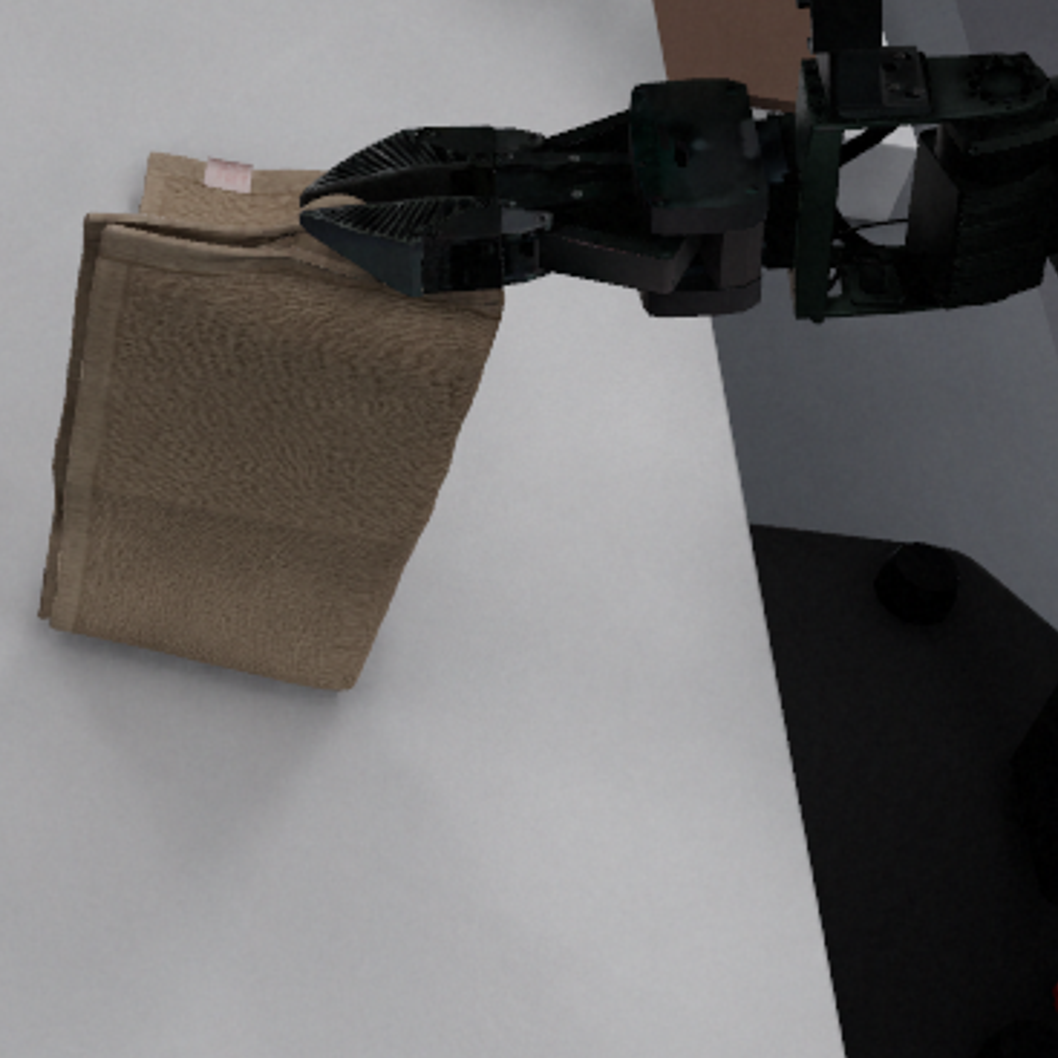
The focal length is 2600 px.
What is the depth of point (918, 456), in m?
2.815
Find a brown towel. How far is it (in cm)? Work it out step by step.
Position in the image: (237, 396)
Endpoints: (66, 372), (452, 460)
Size in the image = sqrt((452 - 66)**2 + (460 - 372)**2) = 396 px
Real size ~ 16.8 cm
Distance from the camera = focal length * real size / size in the image = 2600 * 16.8 / 396 = 110.3 cm
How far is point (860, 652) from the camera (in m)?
2.141
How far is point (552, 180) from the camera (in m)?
1.009
